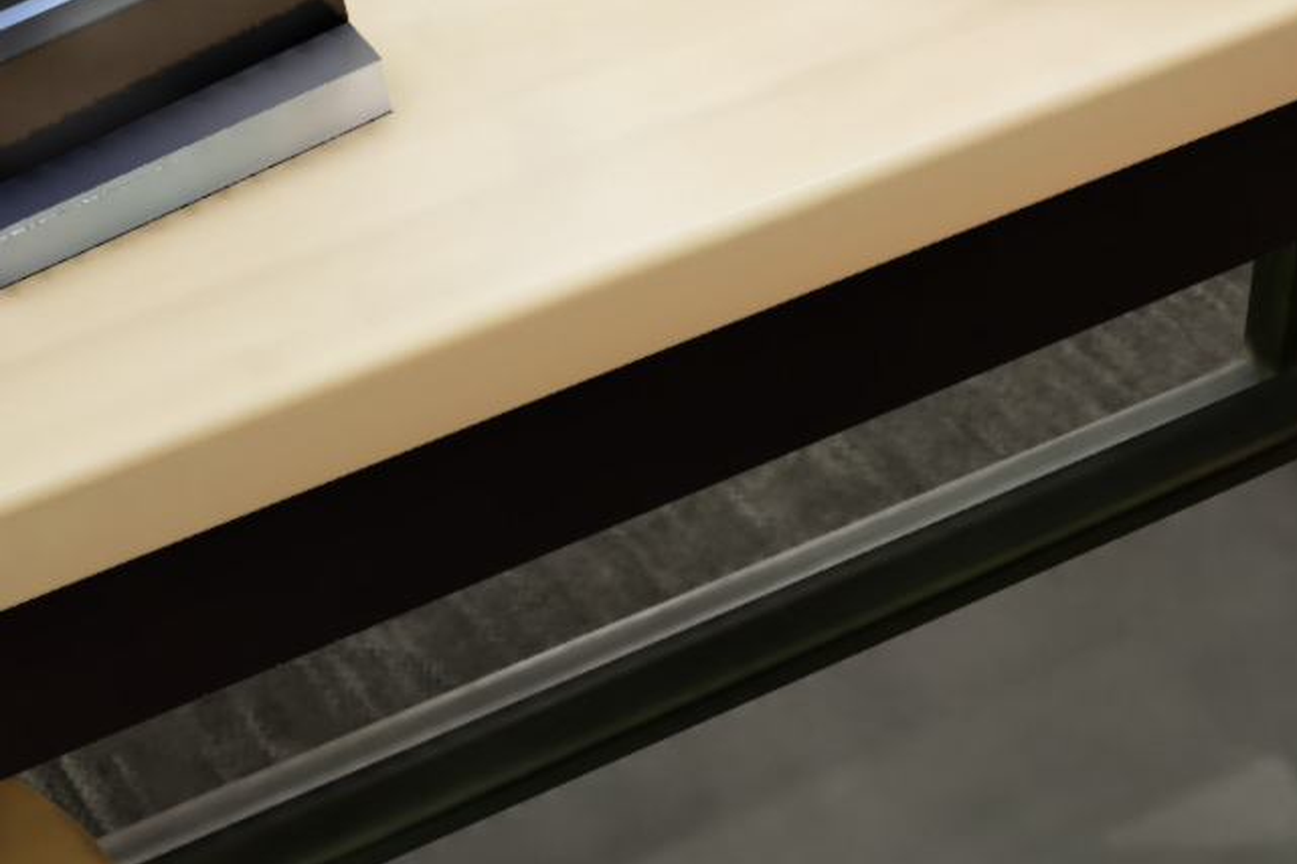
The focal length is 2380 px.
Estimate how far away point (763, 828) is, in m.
1.60
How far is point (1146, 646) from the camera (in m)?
1.69
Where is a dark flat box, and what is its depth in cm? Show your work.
Position in the image: (118, 162)
Edges: (161, 109), (202, 198)
Apparent size = sqrt((202 - 161)^2 + (198 - 109)^2) = 98 px
Actual size ≈ 2.6 cm
Depth = focal length * actual size / apparent size = 2380 * 2.6 / 98 = 63.1 cm
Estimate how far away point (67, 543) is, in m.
0.60
